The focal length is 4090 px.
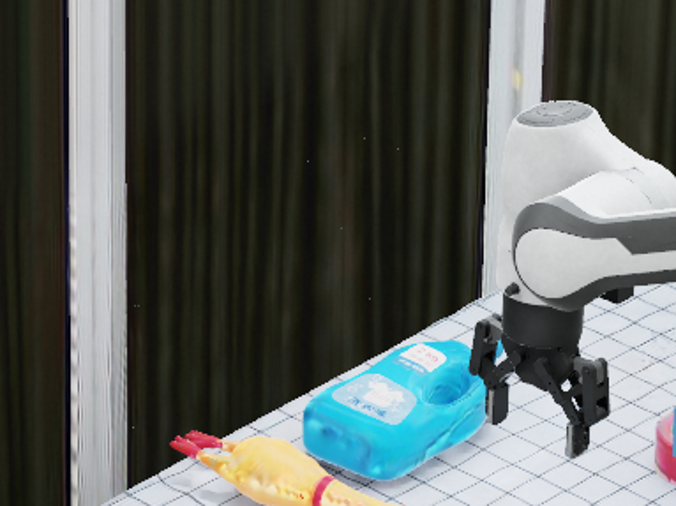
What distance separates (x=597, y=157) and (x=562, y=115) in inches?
2.00

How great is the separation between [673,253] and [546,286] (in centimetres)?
13.1

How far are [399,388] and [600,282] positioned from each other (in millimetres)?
870

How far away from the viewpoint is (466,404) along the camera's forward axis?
14.334 ft

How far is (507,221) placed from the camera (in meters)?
3.678

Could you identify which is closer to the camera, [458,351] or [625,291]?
[625,291]

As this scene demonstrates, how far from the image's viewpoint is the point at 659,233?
3.471m

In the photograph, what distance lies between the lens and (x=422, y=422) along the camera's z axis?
4322 mm

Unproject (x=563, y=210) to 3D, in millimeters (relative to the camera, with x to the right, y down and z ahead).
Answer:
(195, -37, 3528)

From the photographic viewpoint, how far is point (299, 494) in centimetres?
423.0

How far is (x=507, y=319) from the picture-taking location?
3.721 meters

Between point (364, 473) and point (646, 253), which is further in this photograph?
point (364, 473)

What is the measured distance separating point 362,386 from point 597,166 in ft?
2.668

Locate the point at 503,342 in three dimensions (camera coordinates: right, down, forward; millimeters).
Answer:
(153, 83, 3768)

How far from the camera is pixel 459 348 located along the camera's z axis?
445.3 cm

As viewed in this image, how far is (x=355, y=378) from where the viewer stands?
4.387 m

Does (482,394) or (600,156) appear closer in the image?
(600,156)

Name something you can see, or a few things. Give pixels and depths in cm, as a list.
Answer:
- blue bottle (413, 427): 431.1 cm
